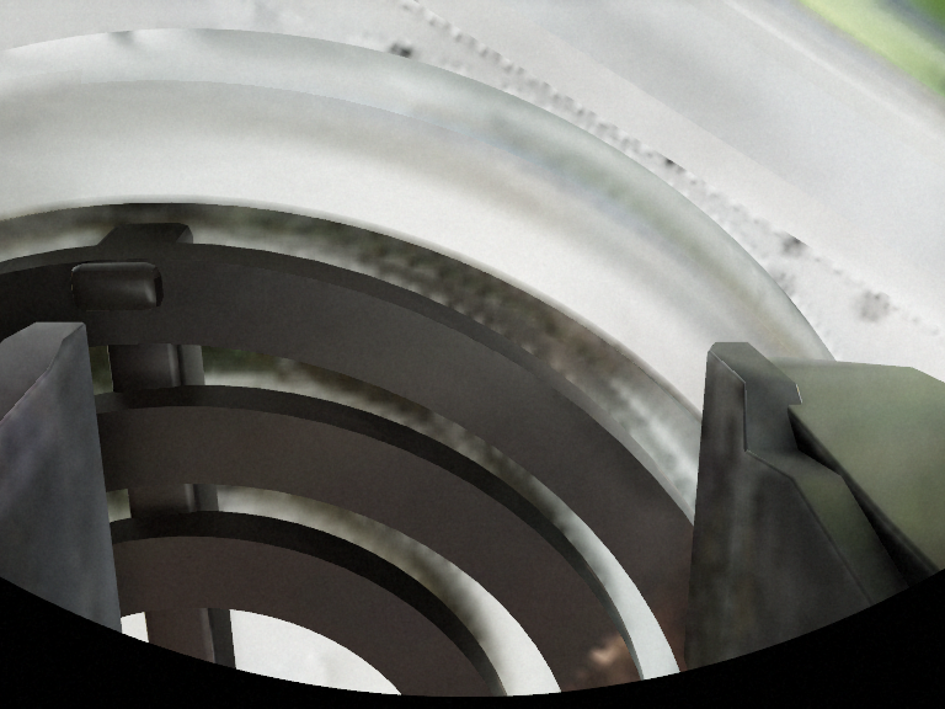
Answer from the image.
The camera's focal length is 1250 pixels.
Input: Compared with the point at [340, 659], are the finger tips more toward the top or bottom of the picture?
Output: The finger tips are closer to the top edge than the point at [340, 659].
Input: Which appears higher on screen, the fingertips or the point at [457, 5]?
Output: In the shot, the point at [457, 5] appears higher than the fingertips.
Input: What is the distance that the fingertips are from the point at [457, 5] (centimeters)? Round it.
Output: Around 4 centimeters to the point at [457, 5].
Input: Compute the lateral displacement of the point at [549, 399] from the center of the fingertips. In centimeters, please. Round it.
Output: Something like 1 centimeter right.
